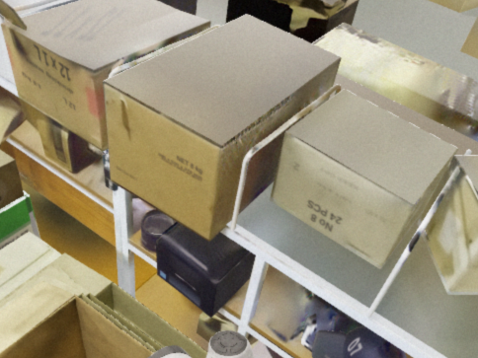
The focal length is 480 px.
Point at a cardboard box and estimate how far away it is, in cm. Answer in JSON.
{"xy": [361, 172], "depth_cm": 100.8}
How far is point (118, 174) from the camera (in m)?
1.12
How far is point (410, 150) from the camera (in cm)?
109.5
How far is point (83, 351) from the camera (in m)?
1.42
